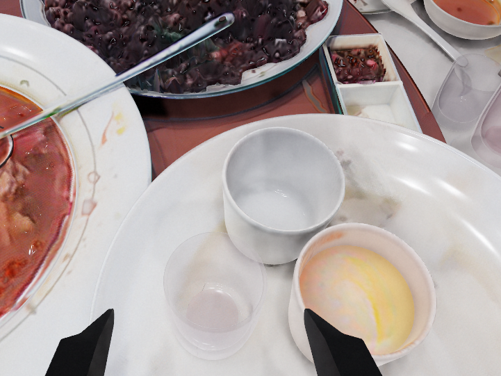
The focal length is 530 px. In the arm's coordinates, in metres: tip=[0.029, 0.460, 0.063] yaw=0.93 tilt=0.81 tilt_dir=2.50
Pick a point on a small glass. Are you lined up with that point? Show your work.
Small glass: pixel (211, 273)
Where the gripper would land if it went straight down: (204, 374)
Error right in the image ≈ 0.004 m
Error up in the image ≈ 0.055 m
Image right, in the arm's axes = (cos(yaw), sin(yaw)) = (cos(0.93), sin(0.93)) = (0.598, 0.802)
Image up, in the arm's axes = (-sin(yaw), cos(yaw)) = (-0.802, 0.598)
Move = error right × image right + error up × image up = 0.004 × (0.598, 0.802) + 0.055 × (-0.802, 0.598) = (-0.042, 0.036) m
Goal = tip + move = (0.029, 0.460) + (-0.042, 0.036) = (-0.013, 0.496) m
Distance to move = √((-0.042)² + 0.036²) = 0.055 m
Lined up (within 0.02 m)? 0.055 ≥ 0.02, so no
